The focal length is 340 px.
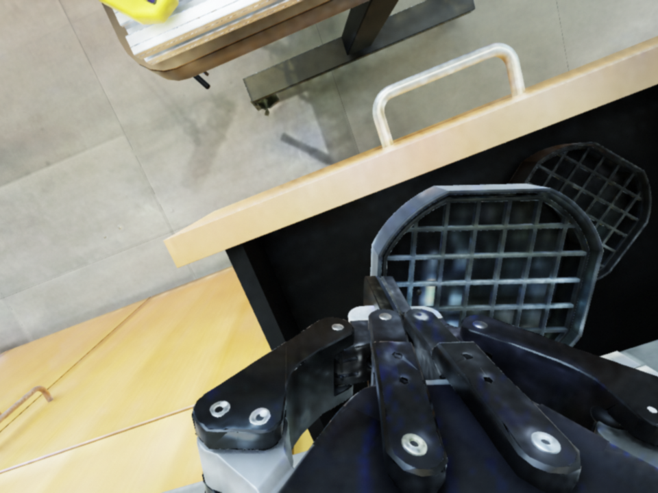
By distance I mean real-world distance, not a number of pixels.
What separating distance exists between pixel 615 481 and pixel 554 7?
1211mm

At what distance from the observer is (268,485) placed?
70mm

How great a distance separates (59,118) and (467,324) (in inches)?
46.31

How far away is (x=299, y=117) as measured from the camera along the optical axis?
0.942m

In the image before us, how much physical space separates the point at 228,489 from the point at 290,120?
96.2 cm

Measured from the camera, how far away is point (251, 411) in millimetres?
80

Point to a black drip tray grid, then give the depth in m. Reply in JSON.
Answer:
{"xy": [412, 228], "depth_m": 0.161}

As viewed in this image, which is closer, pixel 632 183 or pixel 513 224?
pixel 513 224

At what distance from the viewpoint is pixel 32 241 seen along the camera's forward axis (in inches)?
37.98

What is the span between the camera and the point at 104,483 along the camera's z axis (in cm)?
28.3

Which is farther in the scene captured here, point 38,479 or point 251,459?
point 38,479

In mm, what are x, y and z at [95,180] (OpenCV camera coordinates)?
(-686, -193, 937)

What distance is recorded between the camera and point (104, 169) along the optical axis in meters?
0.932

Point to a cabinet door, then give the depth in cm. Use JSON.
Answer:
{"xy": [223, 332], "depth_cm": 50.4}

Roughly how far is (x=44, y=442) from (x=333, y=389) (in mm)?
471

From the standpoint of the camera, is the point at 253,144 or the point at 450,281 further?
the point at 253,144

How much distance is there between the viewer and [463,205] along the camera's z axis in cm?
17.4

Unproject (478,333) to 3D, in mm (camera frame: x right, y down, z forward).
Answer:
(49, 29, 116)

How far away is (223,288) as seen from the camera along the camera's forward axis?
28.77 inches
